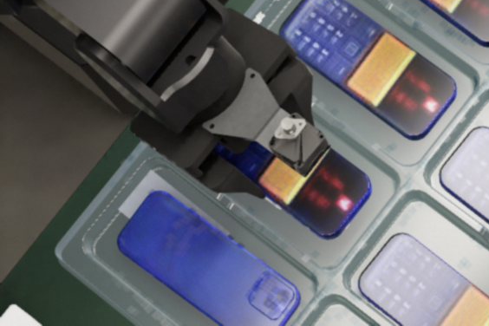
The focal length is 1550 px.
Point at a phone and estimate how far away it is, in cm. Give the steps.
Position in the image: (338, 52)
Endpoints: (294, 8), (441, 116)
Size in the image = sqrt((441 - 294)^2 + (116 - 8)^2) = 182 px
True size ≈ 12.9 cm
Depth = focal length * true size / size in the image = 1550 * 12.9 / 182 = 109.9 cm
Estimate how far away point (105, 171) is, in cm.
109.4
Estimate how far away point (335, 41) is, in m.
1.08
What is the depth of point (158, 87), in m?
0.92
